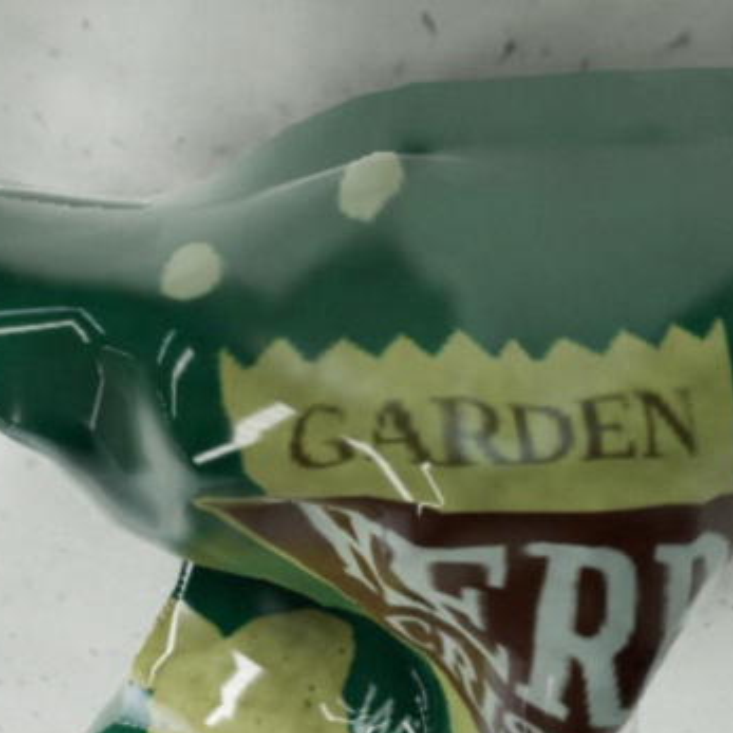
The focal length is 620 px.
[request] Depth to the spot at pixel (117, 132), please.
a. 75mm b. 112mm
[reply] b
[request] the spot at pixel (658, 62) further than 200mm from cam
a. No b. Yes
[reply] a
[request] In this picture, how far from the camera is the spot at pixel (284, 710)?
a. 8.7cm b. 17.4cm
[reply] a
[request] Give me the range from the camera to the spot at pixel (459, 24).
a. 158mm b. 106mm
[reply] b
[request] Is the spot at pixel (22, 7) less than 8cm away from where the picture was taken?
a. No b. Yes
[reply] a
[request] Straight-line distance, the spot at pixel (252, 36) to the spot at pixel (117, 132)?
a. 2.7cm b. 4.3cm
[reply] a
